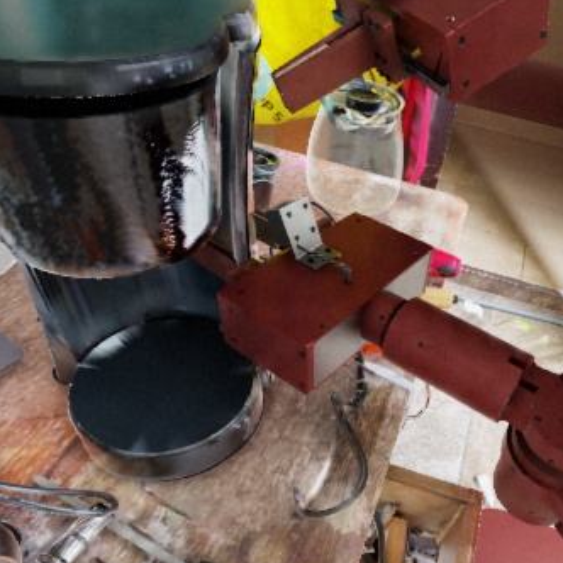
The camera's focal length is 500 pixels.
depth difference (pixel (209, 250) farther than pixel (518, 426)):
12 cm
farther from camera (pixel (226, 356) vs the black coffee maker at (77, 158)):
pixel (226, 356)
pixel (312, 39) z-depth:
91 cm
range to pixel (58, 94):
20 cm
pixel (356, 395) camera distance:
43 cm
